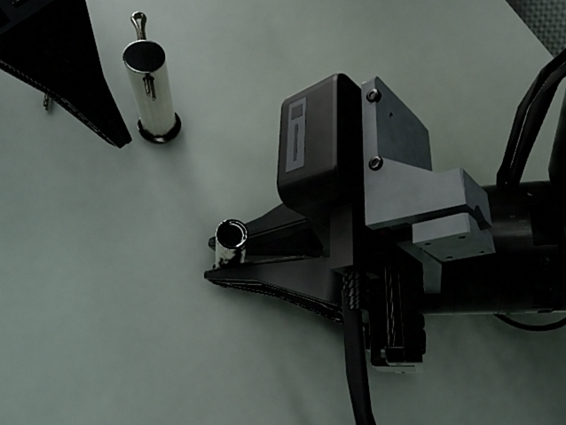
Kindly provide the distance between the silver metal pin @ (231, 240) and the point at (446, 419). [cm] 15cm
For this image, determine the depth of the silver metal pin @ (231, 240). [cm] 20cm
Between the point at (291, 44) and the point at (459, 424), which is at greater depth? The point at (291, 44)
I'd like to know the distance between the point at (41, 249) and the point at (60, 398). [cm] 8cm
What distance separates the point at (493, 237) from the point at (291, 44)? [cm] 21cm
